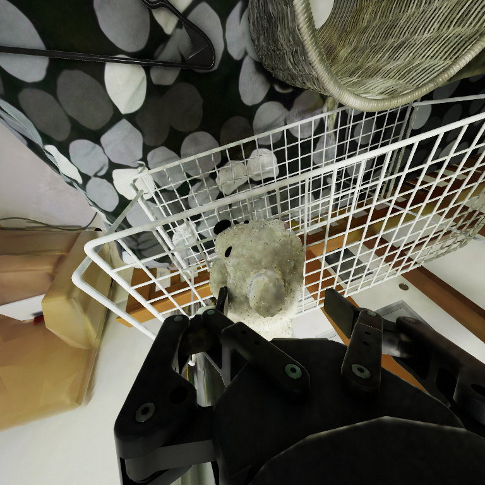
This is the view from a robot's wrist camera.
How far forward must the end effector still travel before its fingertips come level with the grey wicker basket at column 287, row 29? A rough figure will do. 6 cm
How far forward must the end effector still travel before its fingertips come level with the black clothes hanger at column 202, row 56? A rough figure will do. 21 cm
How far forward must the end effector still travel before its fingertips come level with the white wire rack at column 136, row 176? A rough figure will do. 14 cm
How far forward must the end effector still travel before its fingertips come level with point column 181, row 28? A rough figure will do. 19 cm
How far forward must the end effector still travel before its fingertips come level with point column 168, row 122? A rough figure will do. 24 cm
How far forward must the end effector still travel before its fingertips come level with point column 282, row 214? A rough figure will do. 1 cm
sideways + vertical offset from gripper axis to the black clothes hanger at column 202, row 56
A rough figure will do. left by 10 cm, up by 35 cm
